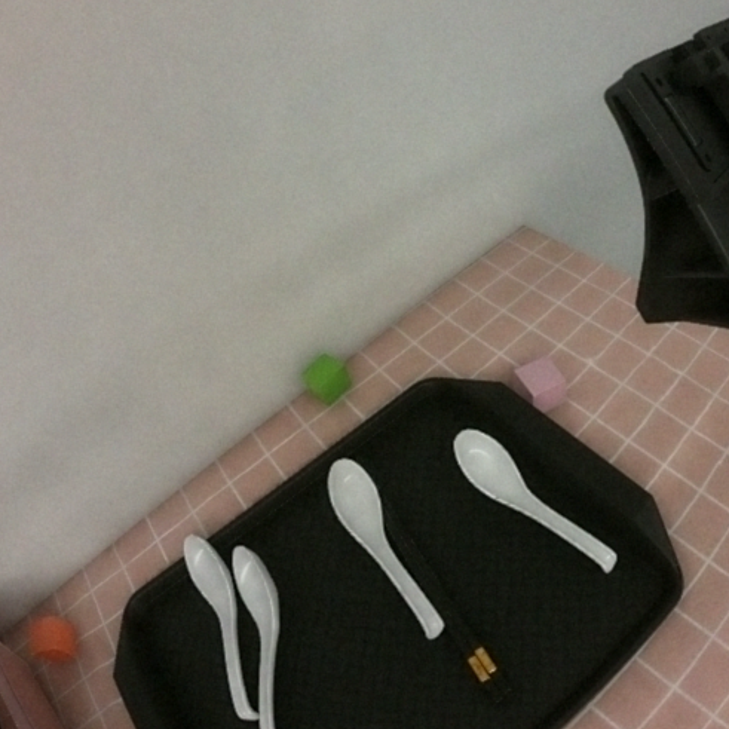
Question: Determine whether the orange cube at (43, 645) or the surface at (91, 146) is closer to the camera.
Answer: surface at (91, 146)

Question: Distance of the white spoon at (196, 550) from camera < 20 centimetres?
Answer: No.

Question: What's the depth of the green cube at (324, 380) in this frame in cm? Just the number.
Answer: 48.9

Question: Under 30 centimetres from the camera, the surface at (560, 167)?
Answer: No.

Question: What's the camera depth reading for the surface at (49, 633) in cm? Just the number.
Answer: 37.8

Question: Depth estimate for the surface at (204, 275), please. Report lengths in cm. Just the number.
Answer: 39.8

Question: From the camera, how far is the surface at (700, 443) in cm? Just the number.
Answer: 37.2

